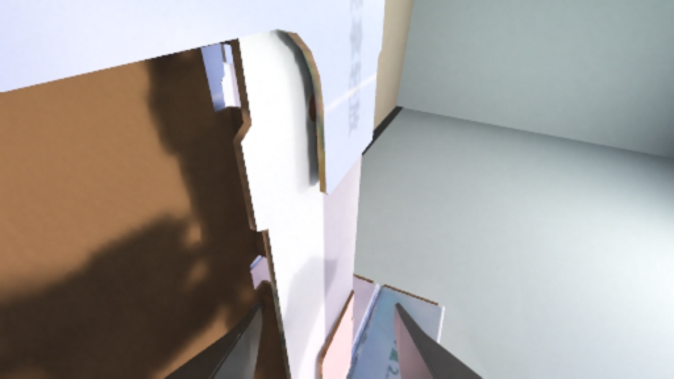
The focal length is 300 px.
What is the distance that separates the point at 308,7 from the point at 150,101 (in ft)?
0.35

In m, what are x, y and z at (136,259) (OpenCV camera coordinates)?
(-0.104, 0.037, 0.158)

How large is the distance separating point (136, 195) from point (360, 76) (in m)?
0.12

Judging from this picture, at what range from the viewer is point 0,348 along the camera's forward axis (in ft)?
0.37

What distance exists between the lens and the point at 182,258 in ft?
0.61

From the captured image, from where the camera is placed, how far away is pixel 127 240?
0.15 m

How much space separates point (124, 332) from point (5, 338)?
0.05 m

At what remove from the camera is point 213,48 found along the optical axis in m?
0.17

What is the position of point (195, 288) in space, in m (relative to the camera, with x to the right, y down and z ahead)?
(-0.096, 0.067, 0.205)

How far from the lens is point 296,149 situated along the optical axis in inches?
4.13

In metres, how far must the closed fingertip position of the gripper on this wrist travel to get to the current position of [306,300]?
0.01

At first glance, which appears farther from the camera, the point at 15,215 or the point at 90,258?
the point at 90,258

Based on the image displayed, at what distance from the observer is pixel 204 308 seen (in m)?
0.22

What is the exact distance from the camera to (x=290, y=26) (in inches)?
2.78

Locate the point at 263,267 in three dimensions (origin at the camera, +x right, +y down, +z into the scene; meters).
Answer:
(-0.116, 0.124, 0.482)

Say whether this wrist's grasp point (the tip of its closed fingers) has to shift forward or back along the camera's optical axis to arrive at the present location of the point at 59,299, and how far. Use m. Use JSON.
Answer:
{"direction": "back", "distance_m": 0.024}

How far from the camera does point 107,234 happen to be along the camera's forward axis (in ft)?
0.46

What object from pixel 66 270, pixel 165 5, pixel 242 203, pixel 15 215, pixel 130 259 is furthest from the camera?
pixel 242 203

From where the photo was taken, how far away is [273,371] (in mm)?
267

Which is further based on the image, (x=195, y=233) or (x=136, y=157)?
(x=195, y=233)

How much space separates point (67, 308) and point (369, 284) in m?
0.37

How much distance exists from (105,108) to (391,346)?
38.2 cm

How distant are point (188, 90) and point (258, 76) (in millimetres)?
105

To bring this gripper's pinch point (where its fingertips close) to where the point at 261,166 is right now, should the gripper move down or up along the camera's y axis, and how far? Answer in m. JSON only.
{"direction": "up", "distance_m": 0.069}

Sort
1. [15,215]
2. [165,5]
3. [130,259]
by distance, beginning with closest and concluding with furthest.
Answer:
[165,5] → [15,215] → [130,259]

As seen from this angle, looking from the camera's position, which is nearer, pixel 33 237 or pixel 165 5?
pixel 165 5

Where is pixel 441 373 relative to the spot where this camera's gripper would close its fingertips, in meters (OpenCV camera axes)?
(0.039, -0.002, -0.052)
